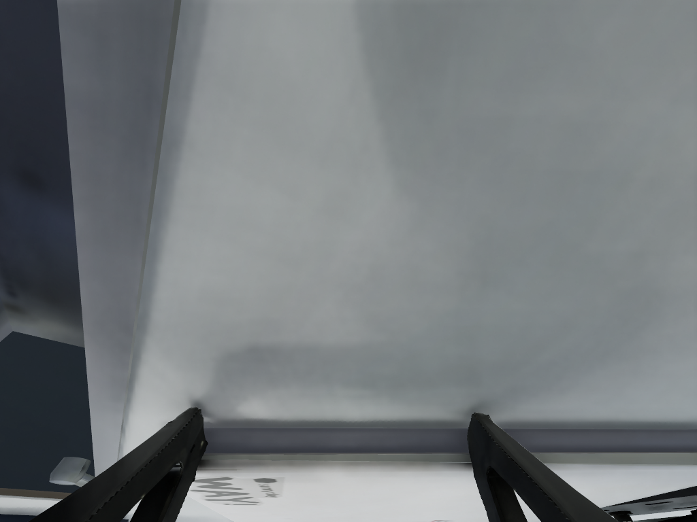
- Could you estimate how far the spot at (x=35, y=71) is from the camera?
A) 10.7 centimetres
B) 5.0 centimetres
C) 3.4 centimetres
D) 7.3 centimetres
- A)
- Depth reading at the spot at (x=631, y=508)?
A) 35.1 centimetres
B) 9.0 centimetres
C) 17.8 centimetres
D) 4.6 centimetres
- C)
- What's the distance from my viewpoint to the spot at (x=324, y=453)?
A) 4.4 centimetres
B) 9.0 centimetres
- B)
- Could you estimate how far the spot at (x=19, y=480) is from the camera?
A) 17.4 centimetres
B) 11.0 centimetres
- A)
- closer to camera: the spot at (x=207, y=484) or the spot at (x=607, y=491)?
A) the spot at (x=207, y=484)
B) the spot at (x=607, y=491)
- A)
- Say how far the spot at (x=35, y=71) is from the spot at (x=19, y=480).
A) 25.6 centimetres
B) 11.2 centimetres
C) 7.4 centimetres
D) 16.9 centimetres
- A)
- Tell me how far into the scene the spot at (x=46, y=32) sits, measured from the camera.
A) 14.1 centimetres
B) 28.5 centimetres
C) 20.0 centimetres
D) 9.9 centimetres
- D)
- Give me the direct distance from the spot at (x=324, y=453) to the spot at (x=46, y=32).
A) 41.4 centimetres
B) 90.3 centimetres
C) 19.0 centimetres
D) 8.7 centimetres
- C)
